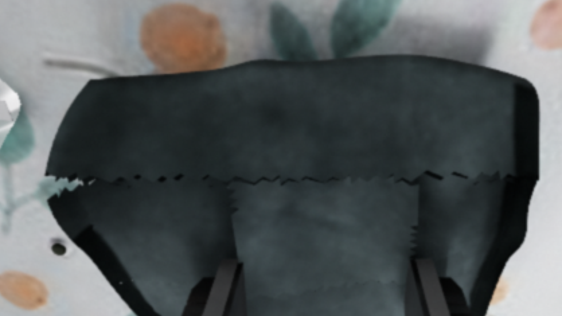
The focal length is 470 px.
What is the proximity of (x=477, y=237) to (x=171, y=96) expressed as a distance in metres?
0.098

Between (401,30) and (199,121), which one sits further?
(401,30)

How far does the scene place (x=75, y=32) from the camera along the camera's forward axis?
0.173 m

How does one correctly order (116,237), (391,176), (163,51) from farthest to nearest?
1. (163,51)
2. (116,237)
3. (391,176)

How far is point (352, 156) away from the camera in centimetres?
12.6

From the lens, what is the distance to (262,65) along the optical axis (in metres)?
0.137

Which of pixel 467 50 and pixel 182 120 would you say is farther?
pixel 467 50

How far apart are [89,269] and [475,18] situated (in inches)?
7.75

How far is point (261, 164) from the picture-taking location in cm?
12.9

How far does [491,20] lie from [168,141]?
10.9 centimetres

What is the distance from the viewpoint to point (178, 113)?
5.31 inches

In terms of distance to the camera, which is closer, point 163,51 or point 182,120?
point 182,120

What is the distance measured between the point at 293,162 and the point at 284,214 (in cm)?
1.7

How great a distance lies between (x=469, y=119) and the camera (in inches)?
4.84

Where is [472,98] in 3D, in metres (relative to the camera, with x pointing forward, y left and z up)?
(0.125, -0.053, 0.016)

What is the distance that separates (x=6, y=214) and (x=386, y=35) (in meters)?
0.179

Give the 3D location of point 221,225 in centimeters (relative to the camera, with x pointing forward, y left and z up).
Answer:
(13.8, 1.7, -1.9)

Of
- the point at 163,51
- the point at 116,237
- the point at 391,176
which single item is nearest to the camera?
the point at 391,176

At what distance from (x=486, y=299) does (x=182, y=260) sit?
96 millimetres

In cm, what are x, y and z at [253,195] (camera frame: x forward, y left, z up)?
(12.9, 0.7, -1.0)

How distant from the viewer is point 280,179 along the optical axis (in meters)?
0.127

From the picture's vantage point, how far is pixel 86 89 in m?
0.130

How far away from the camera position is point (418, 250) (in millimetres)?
138
